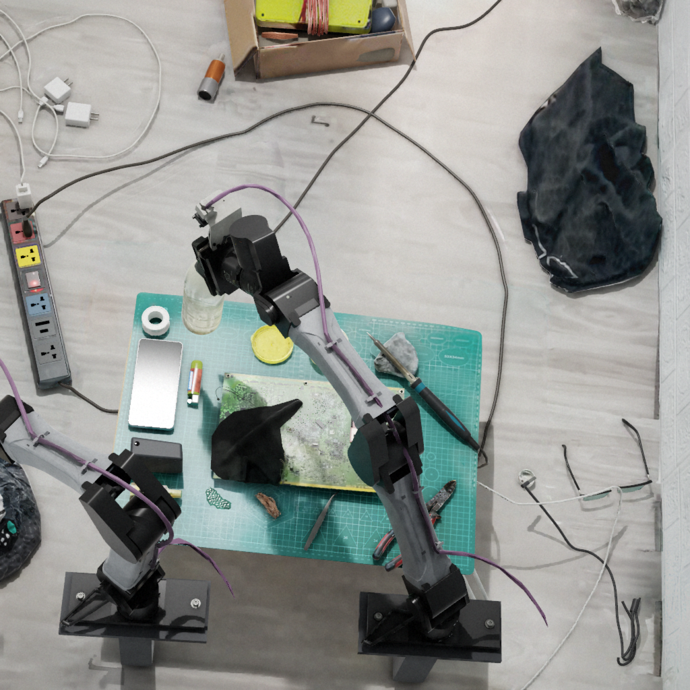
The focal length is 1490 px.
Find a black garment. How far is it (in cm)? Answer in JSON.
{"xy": [614, 234], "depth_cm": 292.0}
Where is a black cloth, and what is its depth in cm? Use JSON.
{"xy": [235, 441], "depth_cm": 243.0}
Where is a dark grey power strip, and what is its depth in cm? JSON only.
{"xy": [33, 281], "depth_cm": 276.8}
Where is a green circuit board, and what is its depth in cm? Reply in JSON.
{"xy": [308, 435], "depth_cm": 244.6}
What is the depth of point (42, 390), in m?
2.73
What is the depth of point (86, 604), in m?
2.29
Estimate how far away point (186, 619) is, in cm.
229.4
